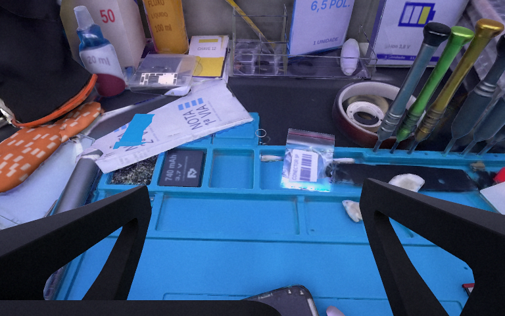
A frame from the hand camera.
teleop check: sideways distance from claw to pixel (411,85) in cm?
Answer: The horizontal offset in the image from the tool tip to pixel (411,85) is 10.8 centimetres right.
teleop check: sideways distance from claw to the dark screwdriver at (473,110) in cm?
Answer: The horizontal offset in the image from the tool tip to the dark screwdriver at (473,110) is 16.0 centimetres right.
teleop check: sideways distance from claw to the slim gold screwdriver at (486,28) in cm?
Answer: The horizontal offset in the image from the tool tip to the slim gold screwdriver at (486,28) is 13.9 centimetres right.
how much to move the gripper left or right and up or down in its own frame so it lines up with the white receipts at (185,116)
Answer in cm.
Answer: To line the gripper up with the white receipts at (185,116) in its own frame, it should move 6.7 centimetres left and 2.7 centimetres down.
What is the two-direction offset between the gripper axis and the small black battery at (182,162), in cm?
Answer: The alignment correction needed for the small black battery at (182,162) in the end effector's frame is 6.1 centimetres left and 4.9 centimetres down.
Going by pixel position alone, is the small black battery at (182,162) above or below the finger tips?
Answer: The small black battery at (182,162) appears above the finger tips in the photo.
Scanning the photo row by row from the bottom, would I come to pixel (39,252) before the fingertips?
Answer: Yes.
